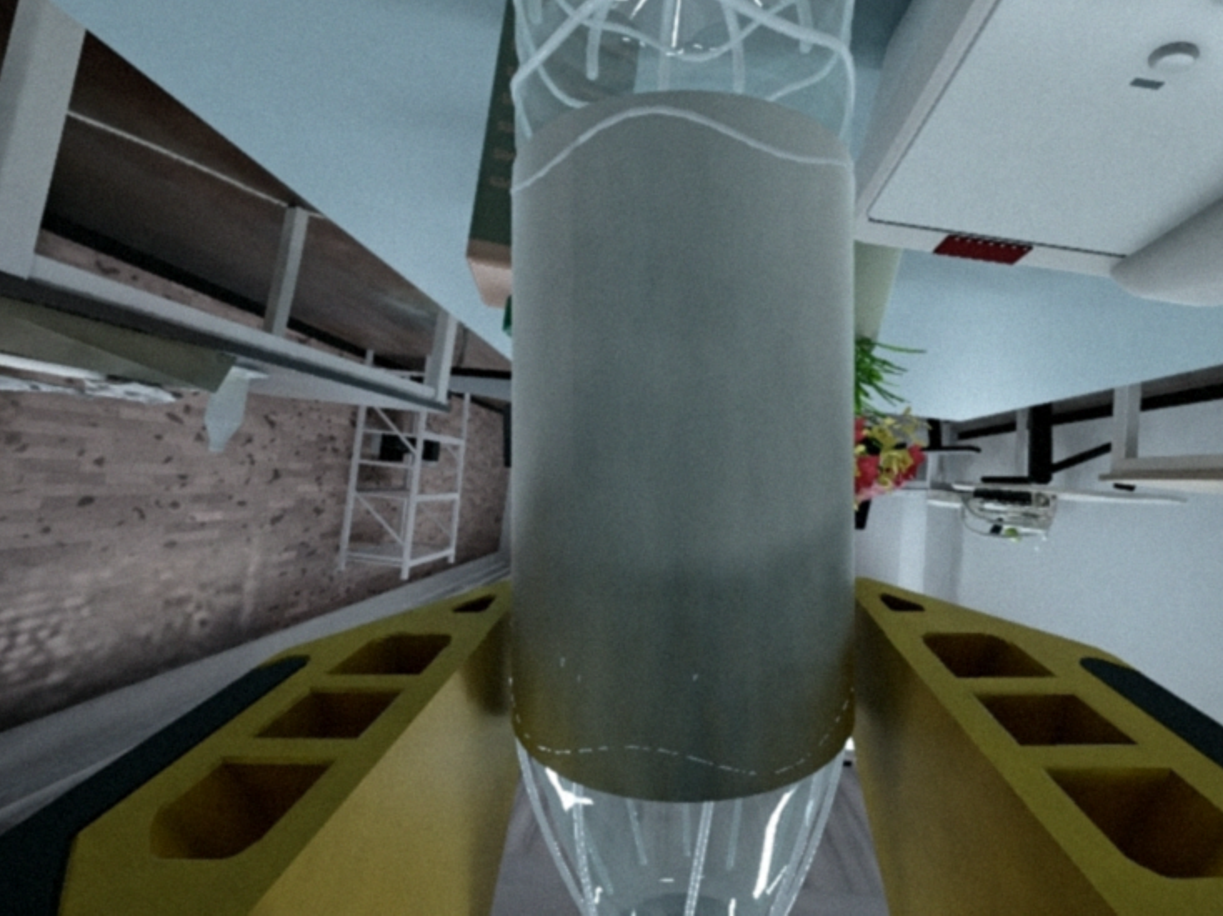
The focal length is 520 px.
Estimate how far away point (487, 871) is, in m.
0.072
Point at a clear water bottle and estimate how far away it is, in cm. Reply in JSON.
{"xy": [700, 207], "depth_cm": 6.0}
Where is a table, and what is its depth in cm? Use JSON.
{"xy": [17, 139], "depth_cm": 78.1}
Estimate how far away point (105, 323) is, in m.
0.911
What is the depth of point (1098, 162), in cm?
15.9
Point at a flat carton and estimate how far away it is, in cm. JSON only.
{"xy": [17, 342], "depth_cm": 82.0}
